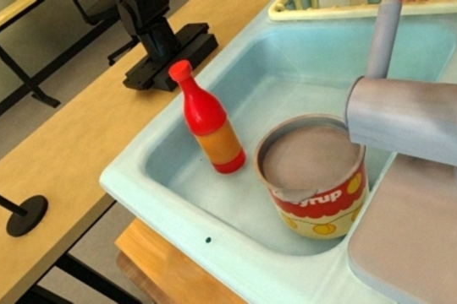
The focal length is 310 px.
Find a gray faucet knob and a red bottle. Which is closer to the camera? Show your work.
Gray faucet knob: pixel (380, 46), depth ≈ 13.1 cm
Red bottle: pixel (198, 114), depth ≈ 23.8 cm
Compare the depths: 13.1 < 23.8
Closer to the camera: gray faucet knob
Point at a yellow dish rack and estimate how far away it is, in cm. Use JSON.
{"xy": [334, 12], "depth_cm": 27.4}
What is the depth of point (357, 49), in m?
0.273
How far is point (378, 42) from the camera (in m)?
0.131
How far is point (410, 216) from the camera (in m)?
0.130
